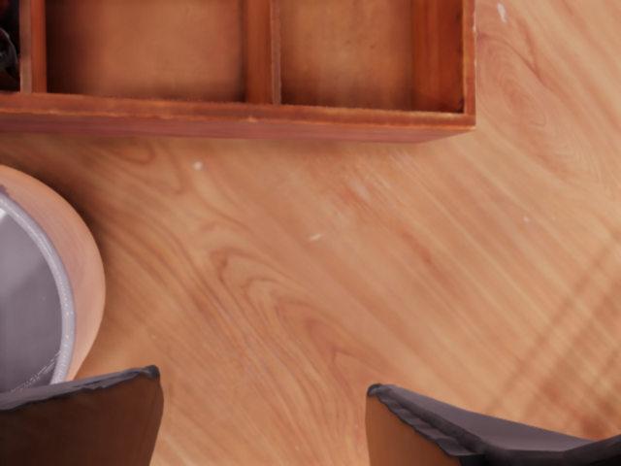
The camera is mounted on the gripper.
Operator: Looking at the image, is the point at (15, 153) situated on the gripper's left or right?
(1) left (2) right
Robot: (1) left
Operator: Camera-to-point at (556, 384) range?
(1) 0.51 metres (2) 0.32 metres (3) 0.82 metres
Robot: (2) 0.32 metres
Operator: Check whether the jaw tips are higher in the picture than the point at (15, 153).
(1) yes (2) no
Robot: (2) no
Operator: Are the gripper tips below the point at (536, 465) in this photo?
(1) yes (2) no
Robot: (2) no
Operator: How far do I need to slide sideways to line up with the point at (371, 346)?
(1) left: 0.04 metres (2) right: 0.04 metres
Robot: (2) right: 0.04 metres
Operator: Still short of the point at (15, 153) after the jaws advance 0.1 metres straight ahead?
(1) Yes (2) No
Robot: (1) Yes
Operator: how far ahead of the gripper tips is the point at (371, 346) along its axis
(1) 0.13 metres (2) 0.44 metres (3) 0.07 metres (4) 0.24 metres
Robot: (1) 0.13 metres
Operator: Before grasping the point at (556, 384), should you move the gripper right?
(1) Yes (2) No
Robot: (1) Yes
